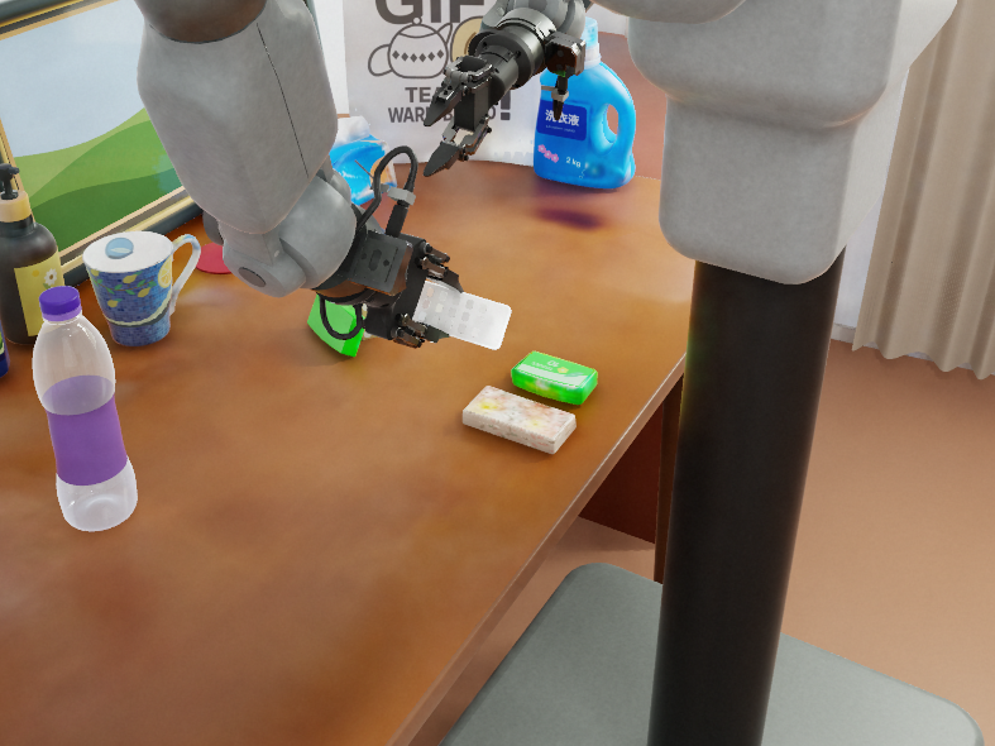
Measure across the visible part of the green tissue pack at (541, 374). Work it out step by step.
True size ≈ 8.6 cm
Endpoints: (514, 366), (592, 390)
Size in the image = √((592 − 514)² + (390 − 366)²) = 82 px
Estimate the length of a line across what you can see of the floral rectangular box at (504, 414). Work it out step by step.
True size ≈ 10.6 cm
Endpoints: (470, 403), (568, 436)
Size in the image = √((568 − 470)² + (436 − 403)²) = 103 px
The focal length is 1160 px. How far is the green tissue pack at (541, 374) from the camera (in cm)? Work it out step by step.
Depth = focal length × true size / size in the image = 1160 × 8.6 / 82 = 121.7 cm
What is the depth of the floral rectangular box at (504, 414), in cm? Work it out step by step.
Depth = focal length × true size / size in the image = 1160 × 10.6 / 103 = 119.4 cm
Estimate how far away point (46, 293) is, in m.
0.944
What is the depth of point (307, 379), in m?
1.241
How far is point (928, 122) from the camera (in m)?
2.352
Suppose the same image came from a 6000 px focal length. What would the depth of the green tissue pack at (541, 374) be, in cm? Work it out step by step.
Depth = focal length × true size / size in the image = 6000 × 8.6 / 82 = 629.3 cm
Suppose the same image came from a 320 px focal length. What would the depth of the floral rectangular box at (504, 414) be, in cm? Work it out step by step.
Depth = focal length × true size / size in the image = 320 × 10.6 / 103 = 32.9 cm
